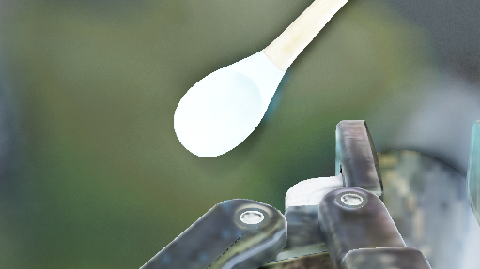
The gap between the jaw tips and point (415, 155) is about 0.346 metres.
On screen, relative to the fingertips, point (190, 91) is higher.
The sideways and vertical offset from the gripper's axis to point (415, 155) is 0.061 metres to the right and 0.150 metres down.
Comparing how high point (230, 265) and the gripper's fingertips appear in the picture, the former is lower.
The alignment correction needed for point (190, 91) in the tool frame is 0.112 metres to the left and 0.114 metres down.
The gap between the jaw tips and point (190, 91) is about 0.378 metres.
